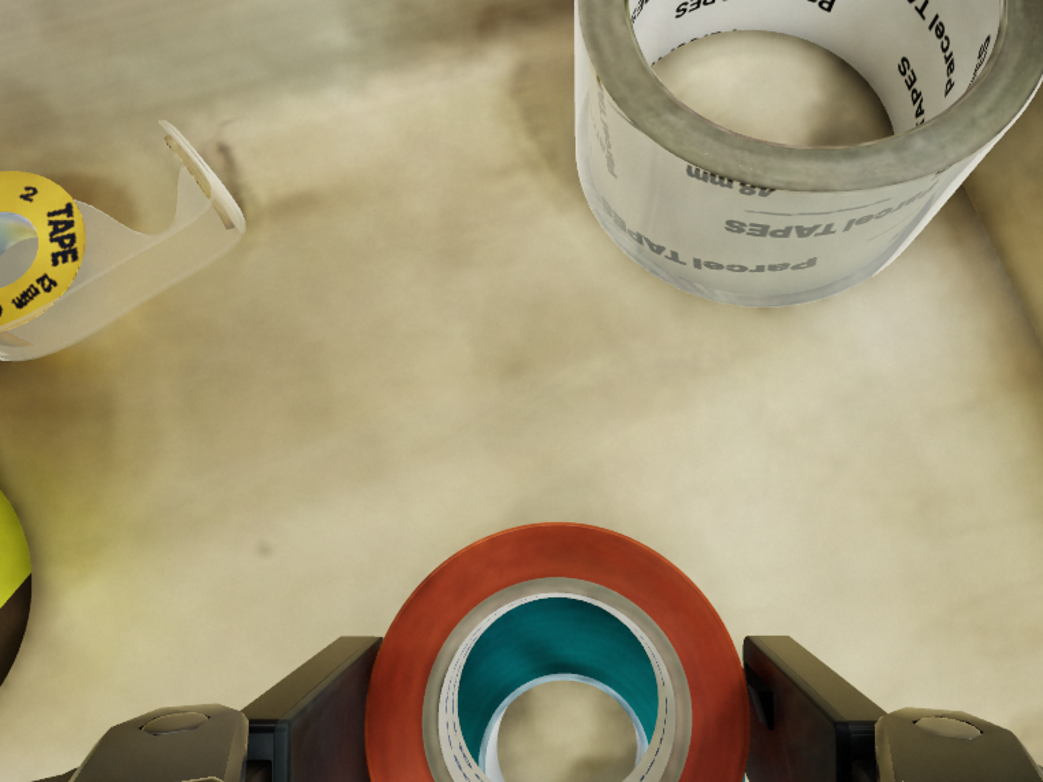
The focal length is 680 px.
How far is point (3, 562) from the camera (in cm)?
15.8
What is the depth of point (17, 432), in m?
0.175
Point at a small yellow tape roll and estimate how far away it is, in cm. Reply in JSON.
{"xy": [40, 245], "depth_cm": 17.1}
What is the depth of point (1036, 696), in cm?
15.8
